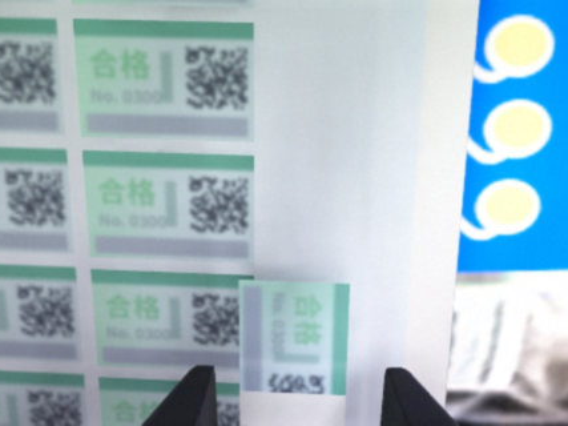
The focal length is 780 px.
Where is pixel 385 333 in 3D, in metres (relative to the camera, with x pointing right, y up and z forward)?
(0.016, -0.019, 0.124)

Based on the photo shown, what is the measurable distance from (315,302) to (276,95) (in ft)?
0.107

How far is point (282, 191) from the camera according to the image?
11.8cm

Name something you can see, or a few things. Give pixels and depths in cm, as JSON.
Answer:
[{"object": "green sticker", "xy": [285, 390], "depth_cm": 12.6}]

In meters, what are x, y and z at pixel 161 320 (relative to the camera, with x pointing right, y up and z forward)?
(-0.020, -0.017, 0.125)

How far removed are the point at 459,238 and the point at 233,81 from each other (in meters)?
0.044

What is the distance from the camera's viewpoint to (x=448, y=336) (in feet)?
0.403

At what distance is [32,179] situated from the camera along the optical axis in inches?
4.73

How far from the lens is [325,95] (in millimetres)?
113

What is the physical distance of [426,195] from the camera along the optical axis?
0.116 metres

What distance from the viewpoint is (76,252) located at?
0.405ft

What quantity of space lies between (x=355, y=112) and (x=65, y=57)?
43 mm

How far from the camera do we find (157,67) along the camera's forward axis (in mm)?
113

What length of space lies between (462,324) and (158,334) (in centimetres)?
5.0

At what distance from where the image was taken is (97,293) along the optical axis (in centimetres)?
12.5

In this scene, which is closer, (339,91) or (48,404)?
(339,91)
